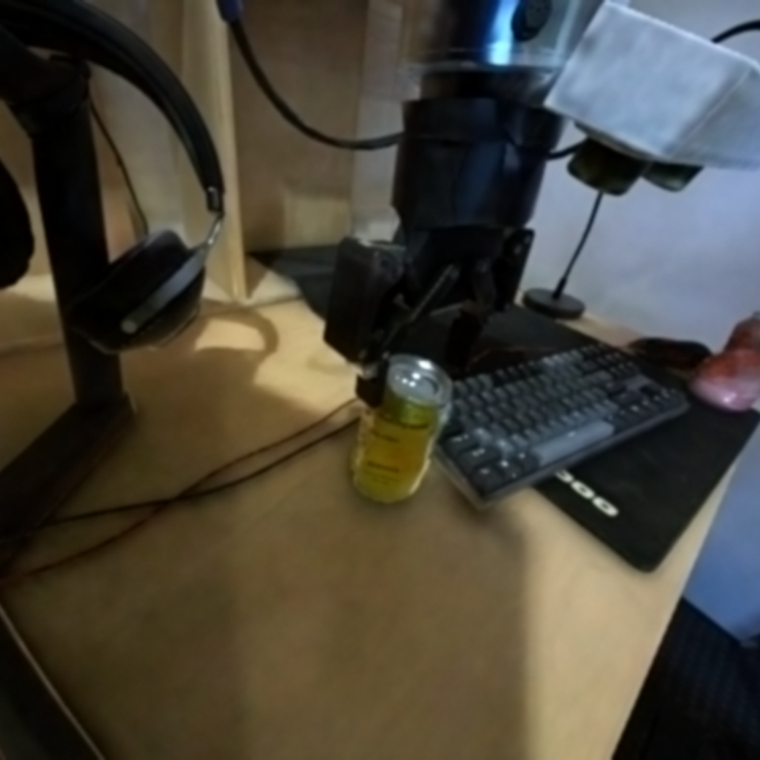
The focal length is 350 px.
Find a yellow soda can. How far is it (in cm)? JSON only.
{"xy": [409, 437], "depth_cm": 24.5}
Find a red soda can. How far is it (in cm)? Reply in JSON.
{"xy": [724, 382], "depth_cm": 44.6}
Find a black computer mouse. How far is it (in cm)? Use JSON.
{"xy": [649, 352], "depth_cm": 54.9}
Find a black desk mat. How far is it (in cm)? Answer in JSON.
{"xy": [672, 464], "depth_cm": 36.6}
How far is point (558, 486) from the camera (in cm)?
32.8
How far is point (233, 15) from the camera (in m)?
0.14
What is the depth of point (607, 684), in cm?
21.1
